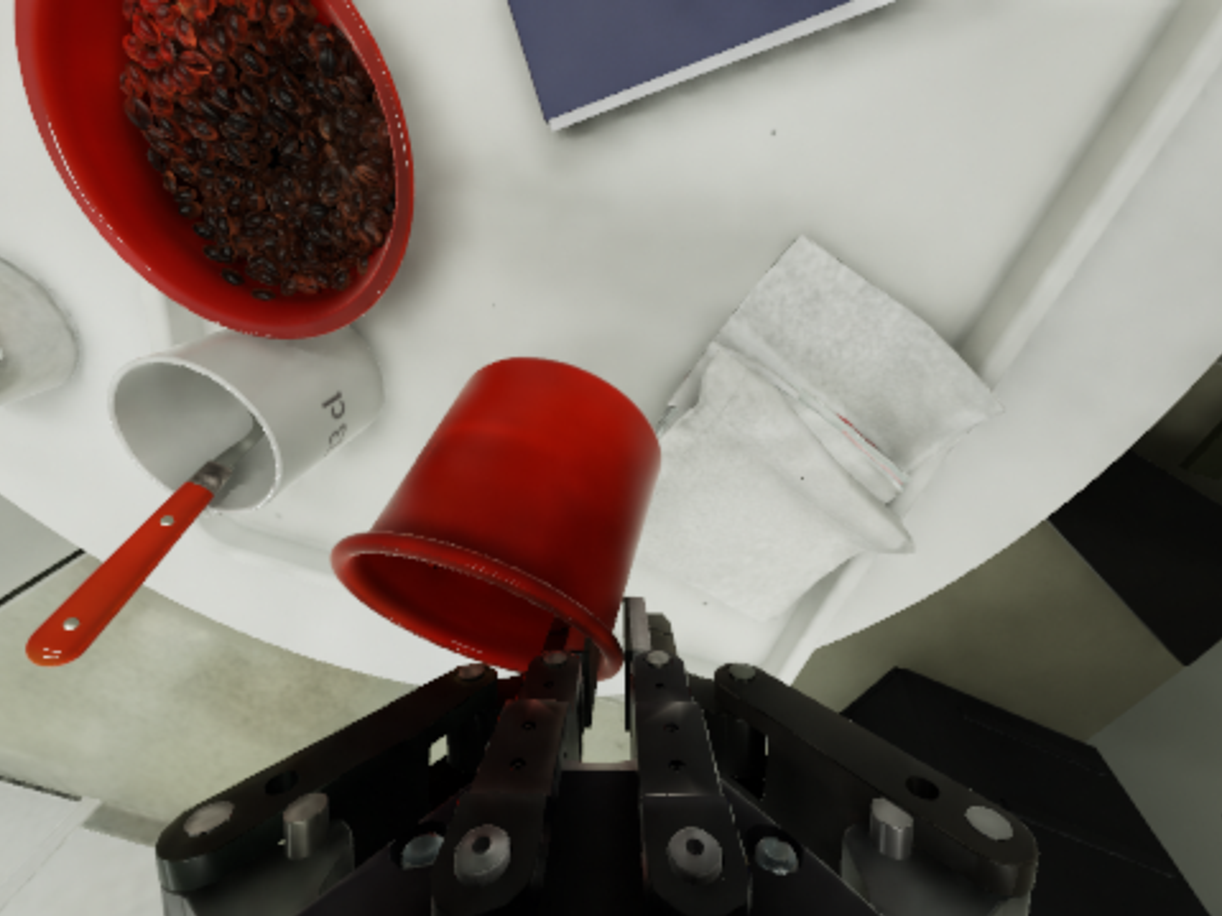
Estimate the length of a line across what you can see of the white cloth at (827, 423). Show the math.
Actual size ≈ 20.5 cm
Edge pixels: (708, 594), (909, 308)
Size in pixels = √((909 − 708)² + (594 − 308)²) = 350 px
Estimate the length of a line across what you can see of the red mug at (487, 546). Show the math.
Actual size ≈ 11.1 cm
Edge pixels: (467, 657), (524, 357)
Size in pixels = √((524 − 467)² + (657 − 357)²) = 305 px
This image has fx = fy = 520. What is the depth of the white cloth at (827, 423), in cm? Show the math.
Depth = focal length × actual size ÷ size in pixels = 520 × 20.5 ÷ 350 = 30.5 cm
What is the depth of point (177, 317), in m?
0.298
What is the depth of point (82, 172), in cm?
22.9
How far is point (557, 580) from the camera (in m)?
0.135
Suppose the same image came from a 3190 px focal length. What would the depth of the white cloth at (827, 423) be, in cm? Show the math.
Depth = focal length × actual size ÷ size in pixels = 3190 × 20.5 ÷ 350 = 186.8 cm
